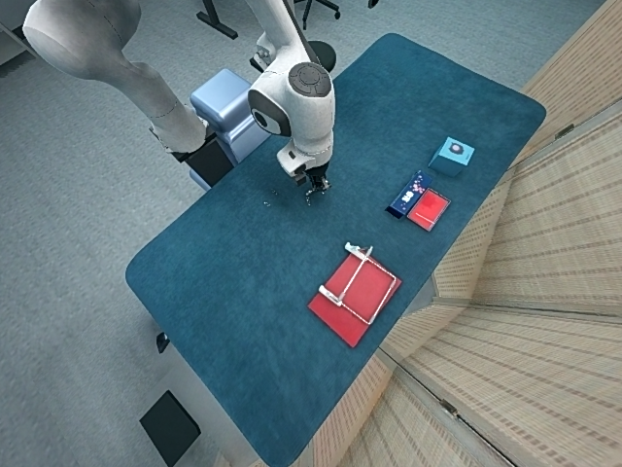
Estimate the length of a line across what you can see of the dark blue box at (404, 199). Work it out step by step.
Real size ≈ 16.8 cm
Edge pixels: (392, 214), (426, 174)
Apparent size = sqrt((426 - 392)^2 + (214 - 174)^2) = 52 px
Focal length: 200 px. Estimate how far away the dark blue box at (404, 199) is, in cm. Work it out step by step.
Distance from the camera = focal length * real size / apparent size = 200 * 16.8 / 52 = 64.6 cm
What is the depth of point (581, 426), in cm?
28.8
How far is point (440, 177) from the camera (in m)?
0.66
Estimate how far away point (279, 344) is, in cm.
54.1
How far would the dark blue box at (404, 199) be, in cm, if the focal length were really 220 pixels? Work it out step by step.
Distance from the camera = focal length * real size / apparent size = 220 * 16.8 / 52 = 71.1 cm
